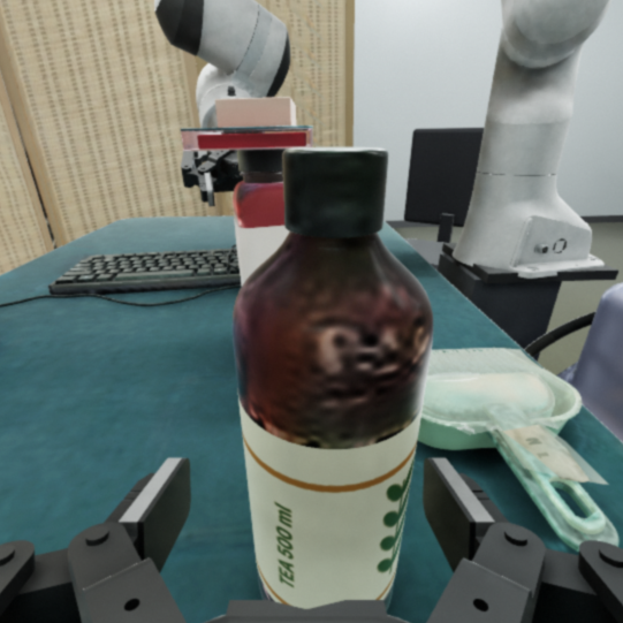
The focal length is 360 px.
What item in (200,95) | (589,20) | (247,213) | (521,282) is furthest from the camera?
(521,282)

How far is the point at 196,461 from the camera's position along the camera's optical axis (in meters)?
0.250

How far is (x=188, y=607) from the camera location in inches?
6.85

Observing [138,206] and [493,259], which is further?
[138,206]

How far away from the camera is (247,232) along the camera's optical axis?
11.54 inches

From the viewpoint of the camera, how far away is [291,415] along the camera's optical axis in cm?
9.9

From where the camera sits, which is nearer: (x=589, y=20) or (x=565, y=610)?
(x=565, y=610)

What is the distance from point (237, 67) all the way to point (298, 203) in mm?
519

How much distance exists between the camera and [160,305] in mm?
475

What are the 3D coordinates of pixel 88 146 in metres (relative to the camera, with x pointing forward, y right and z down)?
(0.992, -0.622, -0.460)

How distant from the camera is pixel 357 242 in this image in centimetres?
9.6

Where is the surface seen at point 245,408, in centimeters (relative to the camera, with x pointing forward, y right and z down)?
(11.3, -2.0, 3.0)

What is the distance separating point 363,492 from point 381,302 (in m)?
0.059

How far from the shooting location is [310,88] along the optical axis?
43.54 inches

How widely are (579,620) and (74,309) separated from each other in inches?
21.08

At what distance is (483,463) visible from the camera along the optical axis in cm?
24.9

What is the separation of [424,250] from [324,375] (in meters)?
1.682
